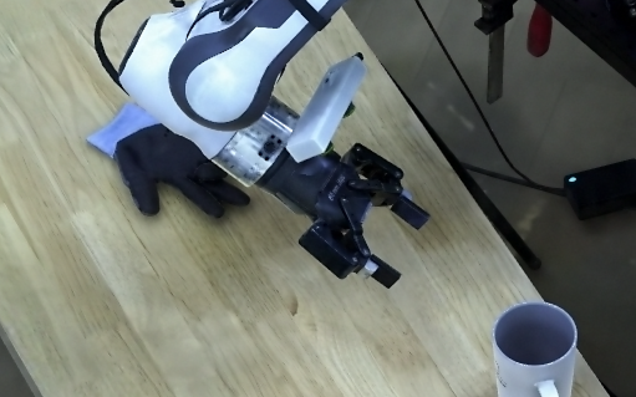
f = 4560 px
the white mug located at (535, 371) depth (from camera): 4.5 metres
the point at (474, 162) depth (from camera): 5.8 metres
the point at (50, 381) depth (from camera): 4.7 metres
